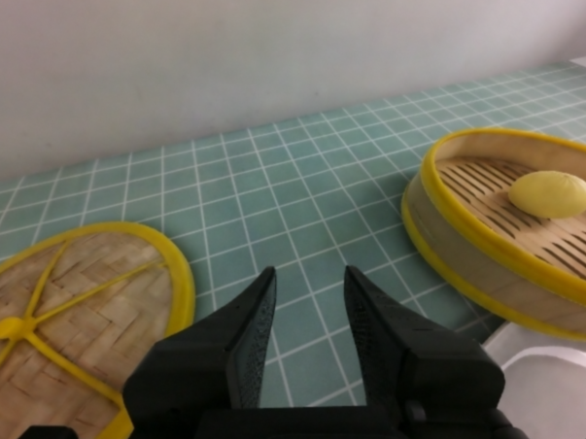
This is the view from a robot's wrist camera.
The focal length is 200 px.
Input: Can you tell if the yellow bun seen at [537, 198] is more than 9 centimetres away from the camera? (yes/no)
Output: Yes
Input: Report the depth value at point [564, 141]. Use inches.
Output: 8 inches
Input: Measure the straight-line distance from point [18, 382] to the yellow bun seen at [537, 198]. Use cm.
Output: 45 centimetres
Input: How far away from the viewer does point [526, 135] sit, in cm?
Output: 23 centimetres
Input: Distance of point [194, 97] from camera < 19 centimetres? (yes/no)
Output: No
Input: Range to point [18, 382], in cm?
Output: 14 centimetres
